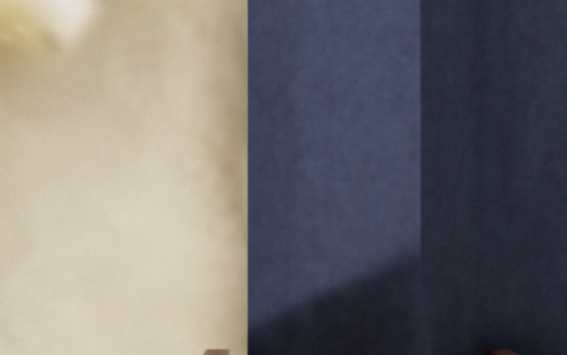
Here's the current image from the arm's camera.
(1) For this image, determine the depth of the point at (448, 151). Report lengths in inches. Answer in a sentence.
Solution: Relative to the camera, the point at (448, 151) sits at a depth of 4.5 inches.
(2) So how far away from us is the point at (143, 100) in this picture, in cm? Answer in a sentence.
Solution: Looking through the camera, the point at (143, 100) is about 20.4 centimetres away.
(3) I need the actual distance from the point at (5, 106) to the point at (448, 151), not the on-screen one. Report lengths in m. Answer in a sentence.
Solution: The segment joining the point at (5, 106) and the point at (448, 151) has a length of 0.127 metres.
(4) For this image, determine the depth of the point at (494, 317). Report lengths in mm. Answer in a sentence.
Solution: Seen from the camera, the point at (494, 317) lies at a depth of 122 millimetres.
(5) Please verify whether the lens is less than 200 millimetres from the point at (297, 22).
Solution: yes
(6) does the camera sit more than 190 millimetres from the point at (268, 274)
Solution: no
